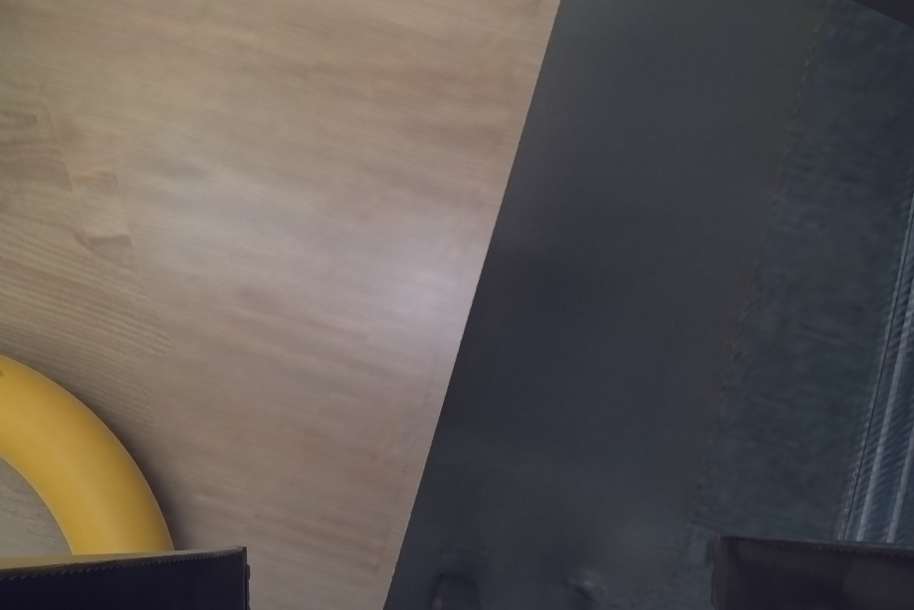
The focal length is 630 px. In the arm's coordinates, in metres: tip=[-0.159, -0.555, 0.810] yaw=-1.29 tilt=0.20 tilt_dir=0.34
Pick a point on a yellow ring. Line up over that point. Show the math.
Yellow ring: at (80, 459)
Where the gripper would land: (442, 430)
Error right in the image ≈ -0.165 m
Error up in the image ≈ 0.007 m (measured in the arm's xy plane; from this camera angle, the point appears below the landing spot)
Image right, in the arm's axes = (cos(yaw), sin(yaw)) = (cos(-1.29), sin(-1.29)) = (0.277, -0.961)
Image up, in the arm's axes = (-sin(yaw), cos(yaw)) = (0.961, 0.277)
Move = error right × image right + error up × image up = -0.165 × (0.277, -0.961) + 0.007 × (0.961, 0.277) = (-0.039, 0.161) m
New position = tip + move = (-0.159, -0.555) + (-0.039, 0.161) = (-0.198, -0.394) m
Length of the move = √((-0.039)² + 0.161²) = 0.166 m
Lined up before the move (within 0.02 m)? 0.166 ≥ 0.02, so no
